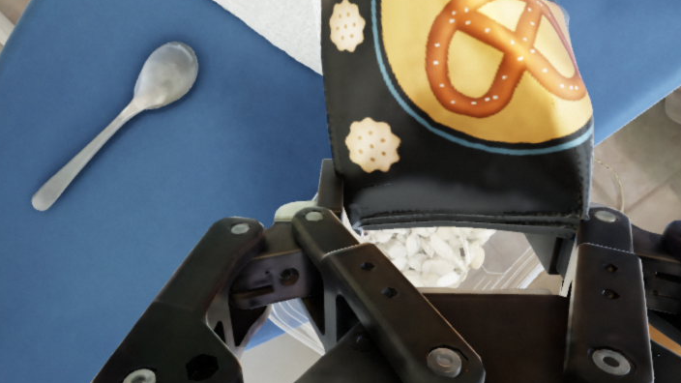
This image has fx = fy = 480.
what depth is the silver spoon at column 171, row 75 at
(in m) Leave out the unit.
0.337

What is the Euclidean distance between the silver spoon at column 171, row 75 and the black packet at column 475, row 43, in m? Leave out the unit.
0.271

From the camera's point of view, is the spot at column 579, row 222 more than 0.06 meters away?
yes

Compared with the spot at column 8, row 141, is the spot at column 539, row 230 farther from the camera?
no

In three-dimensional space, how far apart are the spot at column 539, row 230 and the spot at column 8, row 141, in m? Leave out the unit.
0.376

